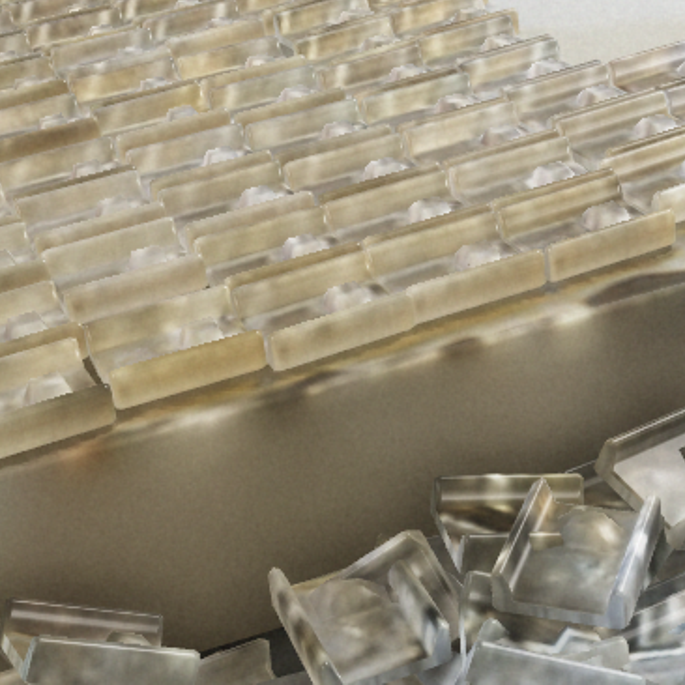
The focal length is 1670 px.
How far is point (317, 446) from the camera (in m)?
0.169
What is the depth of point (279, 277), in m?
0.179
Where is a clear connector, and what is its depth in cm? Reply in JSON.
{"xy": [553, 579], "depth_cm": 15.7}
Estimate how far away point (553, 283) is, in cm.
18.0
